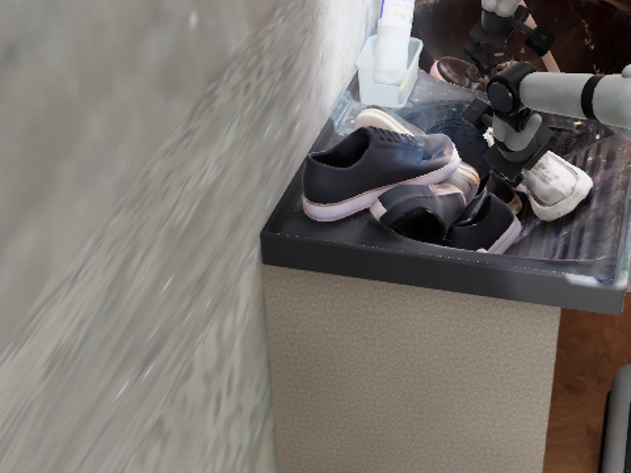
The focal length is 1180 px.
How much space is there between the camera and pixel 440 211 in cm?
180.8

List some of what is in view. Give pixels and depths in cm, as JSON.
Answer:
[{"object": "black sneaker", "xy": [388, 165], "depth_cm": 179.6}, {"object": "white bottle", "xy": [383, 56], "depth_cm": 207.7}, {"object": "black shoe", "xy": [417, 215], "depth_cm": 189.9}]

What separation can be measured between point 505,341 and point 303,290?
31.2 cm

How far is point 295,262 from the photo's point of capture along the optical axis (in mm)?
1754

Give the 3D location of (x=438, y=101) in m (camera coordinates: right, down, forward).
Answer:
(0.218, -0.239, 2.087)

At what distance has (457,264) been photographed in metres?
1.673

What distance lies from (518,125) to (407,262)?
0.269 metres

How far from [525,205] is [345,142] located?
0.381 m

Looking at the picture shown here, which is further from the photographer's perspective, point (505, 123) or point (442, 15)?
point (442, 15)

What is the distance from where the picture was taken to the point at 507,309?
170.2cm

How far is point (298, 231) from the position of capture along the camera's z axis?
1.781 metres

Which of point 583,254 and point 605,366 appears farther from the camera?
point 605,366

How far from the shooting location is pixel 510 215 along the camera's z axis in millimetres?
1924

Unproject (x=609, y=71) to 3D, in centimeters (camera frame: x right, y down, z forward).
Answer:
(59.4, -33.4, 238.2)

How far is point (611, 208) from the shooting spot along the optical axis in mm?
1809

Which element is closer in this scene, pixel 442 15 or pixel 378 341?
pixel 378 341

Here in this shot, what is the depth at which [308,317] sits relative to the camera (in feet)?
5.960

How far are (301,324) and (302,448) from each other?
27.7 centimetres
